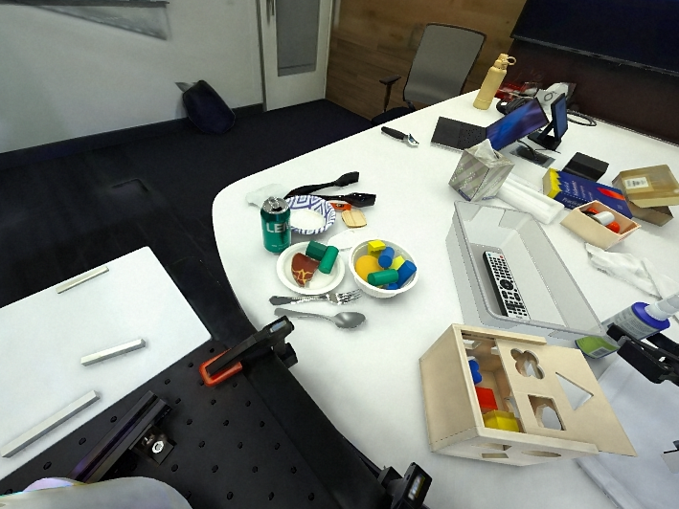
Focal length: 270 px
Q1. Work out how far the small wooden box at pixel (594, 237) is from the camera's viewpoint.
A1. 81.1cm.

Q2. Work out how far the wooden shape sorter at pixel (498, 369) is from the camera's viewpoint.
A2. 48.7cm.

Q3. Work out how far the white rectangular slab at pixel (135, 313) is from the camera's viewpoint.
A3. 33.2cm.

Q4. Work out how far the touch panel at pixel (559, 104) is from the camera's viewpoint.
A4. 121.6cm.

